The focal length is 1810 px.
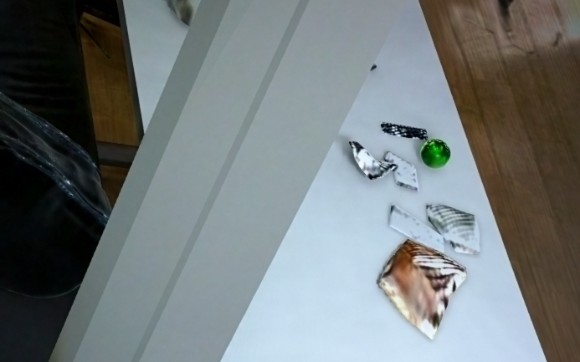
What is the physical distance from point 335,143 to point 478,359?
60.1 centimetres

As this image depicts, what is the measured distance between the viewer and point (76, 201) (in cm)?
340.3

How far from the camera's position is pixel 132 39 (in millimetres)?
3859

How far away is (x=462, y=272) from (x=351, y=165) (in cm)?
34.1

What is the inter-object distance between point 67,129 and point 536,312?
1.52 meters

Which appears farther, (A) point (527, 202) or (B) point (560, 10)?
(B) point (560, 10)

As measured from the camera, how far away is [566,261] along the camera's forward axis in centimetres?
500.6

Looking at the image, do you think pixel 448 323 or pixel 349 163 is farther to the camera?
pixel 349 163

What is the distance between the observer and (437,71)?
4.15 meters

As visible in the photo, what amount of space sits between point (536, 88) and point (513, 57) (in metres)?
0.14

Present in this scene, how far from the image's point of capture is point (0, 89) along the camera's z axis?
3927 millimetres

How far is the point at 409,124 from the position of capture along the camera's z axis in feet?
13.04

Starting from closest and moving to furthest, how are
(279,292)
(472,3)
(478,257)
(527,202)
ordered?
1. (279,292)
2. (478,257)
3. (527,202)
4. (472,3)

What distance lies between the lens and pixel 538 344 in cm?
361.2

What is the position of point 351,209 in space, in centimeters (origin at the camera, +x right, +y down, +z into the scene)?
(12.7, 5.8, 371.0)

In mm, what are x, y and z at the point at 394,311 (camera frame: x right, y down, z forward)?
(205, 255, 3537)

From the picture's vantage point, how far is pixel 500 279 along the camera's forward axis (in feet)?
12.18
